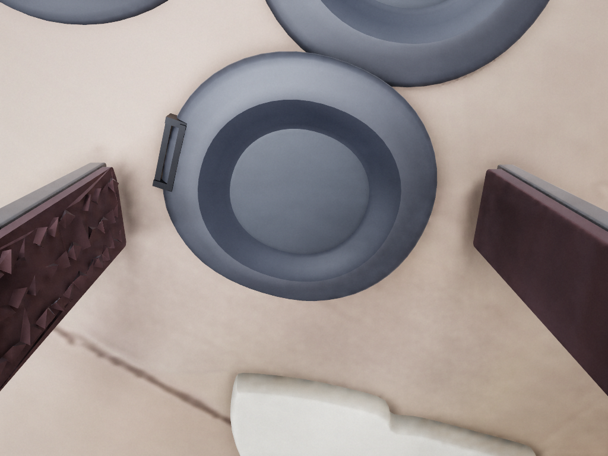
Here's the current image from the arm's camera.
Depth of the point at column 180, row 211 from the viewer? (in centimetres) Answer in a sentence.
Looking through the camera, the point at column 180, row 211 is about 10.5 centimeters away.

how far is the point at column 314, row 353 from the shallow round container at column 280, row 192 in real life
(in centimetres) Answer in a sentence.
A straight line from the shallow round container at column 280, row 192 to the point at column 314, row 353 would be 5.2 centimeters long.

how far the point at column 120, row 143 from the point at column 564, row 330
(in centimetres) Answer in a sentence.
The actual distance between the point at column 120, row 143 and the point at column 564, row 330 is close to 9.8 centimeters.

